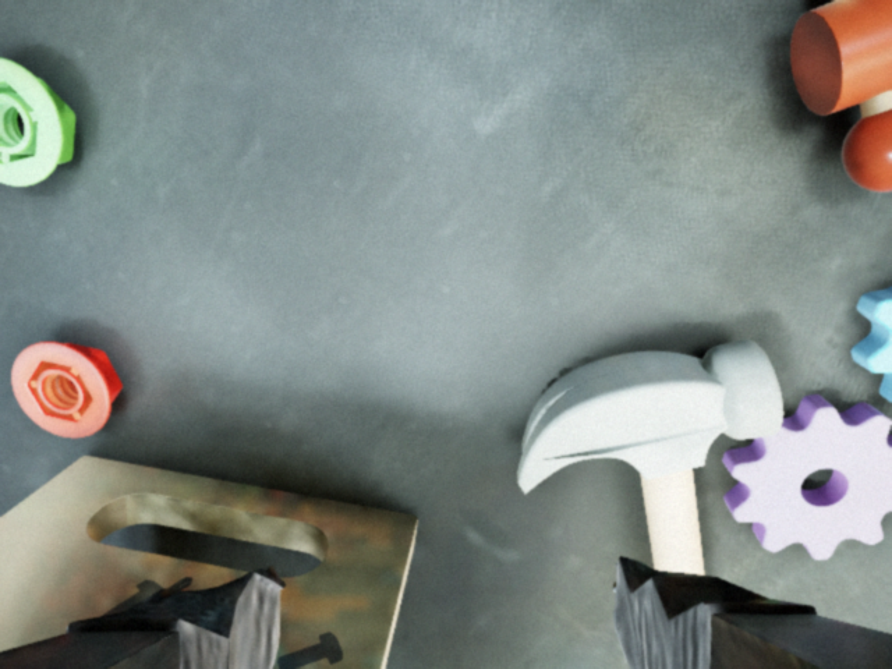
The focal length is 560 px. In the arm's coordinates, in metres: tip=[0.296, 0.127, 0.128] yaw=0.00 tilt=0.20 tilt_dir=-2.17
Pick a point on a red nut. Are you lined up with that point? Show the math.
Red nut: at (41, 371)
Where the gripper would land: (482, 370)
Offset right in the image ≈ -0.147 m
Offset up in the image ≈ -0.003 m
Image right, in the arm's axes = (cos(yaw), sin(yaw)) = (cos(0.00), sin(0.00)) = (1.000, 0.000)
Image up, in the arm's axes = (-sin(yaw), cos(yaw)) = (0.000, 1.000)
Move = offset right × image right + offset up × image up = -0.147 × (1.000, 0.000) + (-0.003) × (0.000, 1.000) = (-0.147, -0.003) m
New position = tip + move = (0.296, 0.127) + (-0.147, -0.003) = (0.149, 0.124) m
Distance to move = √((-0.147)² + (-0.003)²) = 0.147 m
Lined up (within 0.02 m)? 0.147 ≥ 0.02, so no
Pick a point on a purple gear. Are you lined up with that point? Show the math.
Purple gear: at (860, 432)
Where the gripper would land: (482, 370)
Offset right in the image ≈ 0.110 m
Offset up in the image ≈ -0.011 m
Image right, in the arm's axes = (cos(yaw), sin(yaw)) = (cos(0.00), sin(0.00)) = (1.000, 0.000)
Image up, in the arm's axes = (-sin(yaw), cos(yaw)) = (0.000, 1.000)
Move = offset right × image right + offset up × image up = 0.110 × (1.000, 0.000) + (-0.011) × (0.000, 1.000) = (0.110, -0.011) m
New position = tip + move = (0.296, 0.127) + (0.110, -0.011) = (0.406, 0.116) m
Distance to move = √(0.110² + (-0.011)²) = 0.111 m
Lined up (within 0.02 m)? 0.111 ≥ 0.02, so no
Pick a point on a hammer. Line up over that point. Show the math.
Hammer: at (648, 416)
Where the gripper would land: (482, 370)
Offset right in the image ≈ 0.046 m
Offset up in the image ≈ -0.001 m
Image right, in the arm's axes = (cos(yaw), sin(yaw)) = (cos(0.00), sin(0.00)) = (1.000, 0.000)
Image up, in the arm's axes = (-sin(yaw), cos(yaw)) = (0.000, 1.000)
Move = offset right × image right + offset up × image up = 0.046 × (1.000, 0.000) + (-0.001) × (0.000, 1.000) = (0.046, -0.001) m
New position = tip + move = (0.296, 0.127) + (0.046, -0.001) = (0.342, 0.126) m
Distance to move = √(0.046² + (-0.001)²) = 0.046 m
Already lined up (within 0.02 m)? 0.046 ≥ 0.02, so no
